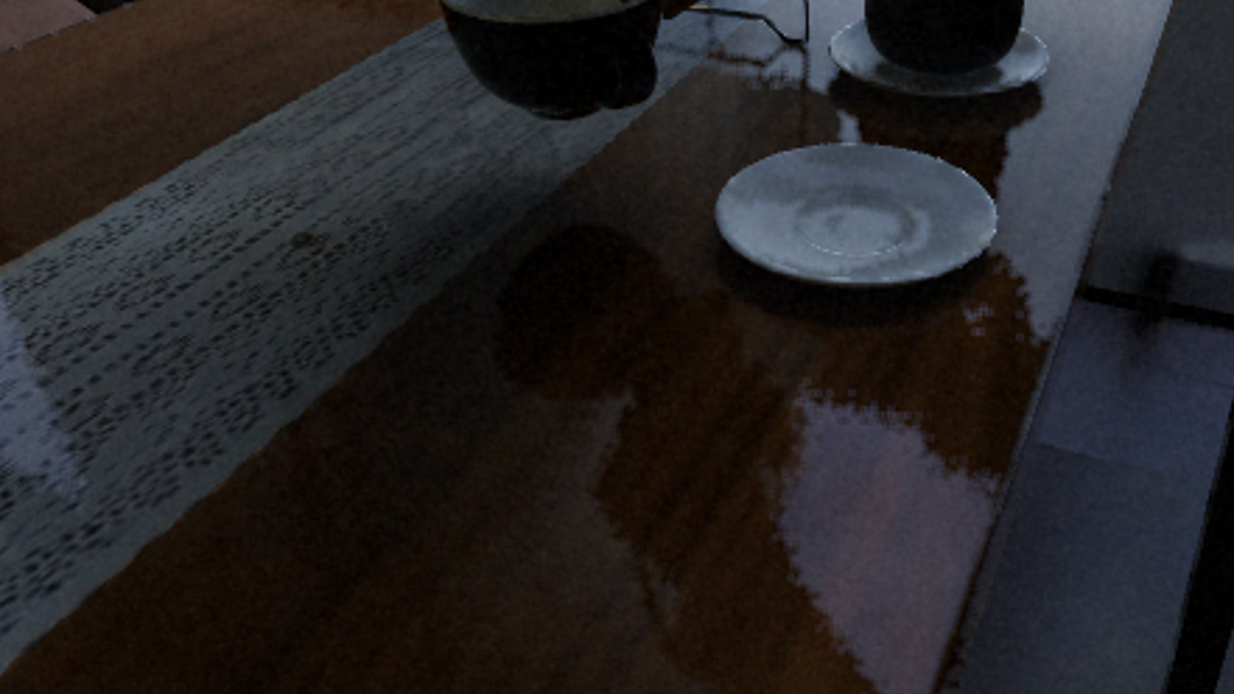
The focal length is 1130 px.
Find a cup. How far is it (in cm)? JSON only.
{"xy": [541, 57], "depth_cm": 49.7}
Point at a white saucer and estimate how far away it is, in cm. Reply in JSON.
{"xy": [854, 205], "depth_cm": 54.6}
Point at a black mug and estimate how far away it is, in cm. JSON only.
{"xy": [944, 4], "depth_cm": 62.8}
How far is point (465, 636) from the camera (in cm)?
33.7
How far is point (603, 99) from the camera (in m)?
0.505
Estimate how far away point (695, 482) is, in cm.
39.2
